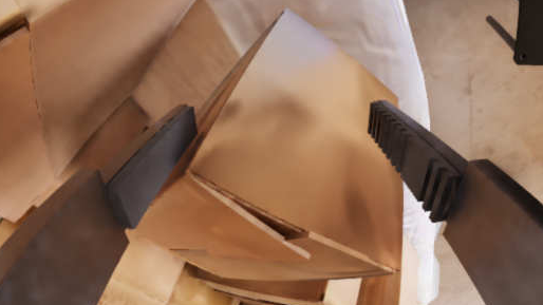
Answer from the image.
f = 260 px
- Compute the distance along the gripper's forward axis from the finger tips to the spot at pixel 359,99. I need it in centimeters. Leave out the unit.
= 4.2
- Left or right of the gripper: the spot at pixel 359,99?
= right
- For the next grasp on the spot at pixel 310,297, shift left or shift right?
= right
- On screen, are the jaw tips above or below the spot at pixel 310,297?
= above
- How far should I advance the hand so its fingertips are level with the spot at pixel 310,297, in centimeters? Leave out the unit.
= 2.9
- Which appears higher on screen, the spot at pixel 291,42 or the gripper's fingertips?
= the spot at pixel 291,42
